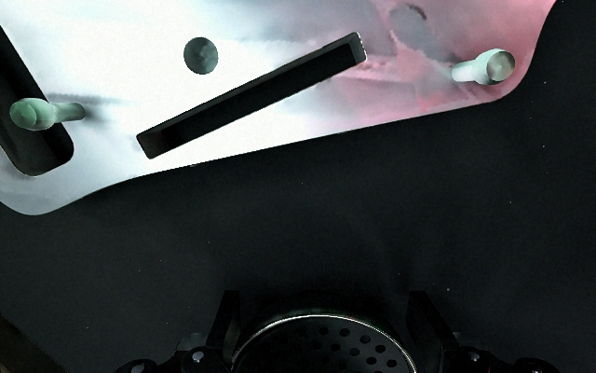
**Question:** How far must you still advance to be level with the spot at pixel (20, 349)?
**Answer:** About 2.2 centimeters.

**Question:** vertical gripper-frame offset to the spot at pixel (20, 349)?
**Answer:** 5.8 centimeters down.

**Question:** Which way is the spot at pixel (20, 349), left or right of the gripper jaws?
**Answer:** Left.

